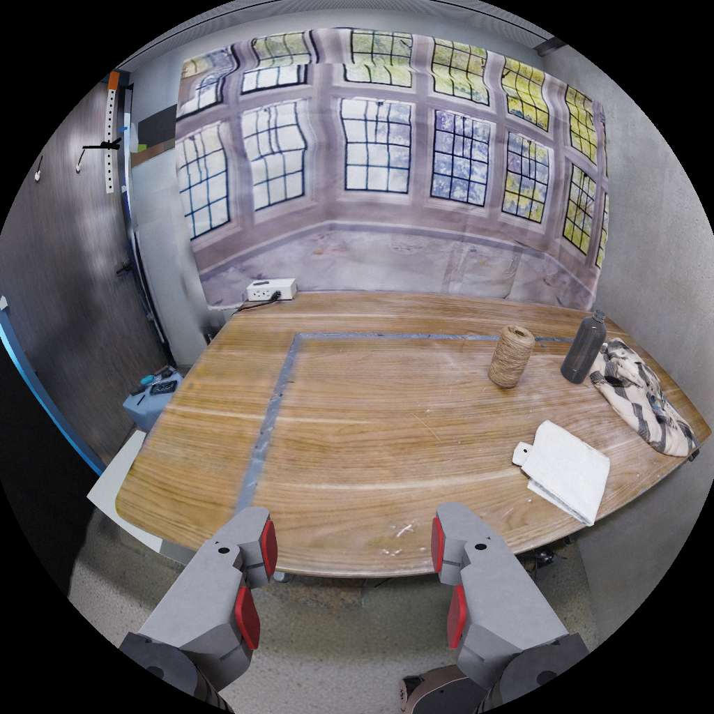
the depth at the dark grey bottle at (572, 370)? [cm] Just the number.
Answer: 42.7
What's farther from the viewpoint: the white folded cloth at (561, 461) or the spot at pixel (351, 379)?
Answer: spot at pixel (351, 379)
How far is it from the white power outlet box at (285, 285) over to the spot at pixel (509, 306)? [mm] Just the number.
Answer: 711
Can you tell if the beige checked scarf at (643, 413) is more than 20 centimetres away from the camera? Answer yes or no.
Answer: yes
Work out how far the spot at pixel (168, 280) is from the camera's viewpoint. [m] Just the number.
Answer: 1.438
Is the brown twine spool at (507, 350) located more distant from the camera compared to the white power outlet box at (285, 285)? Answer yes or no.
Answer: no
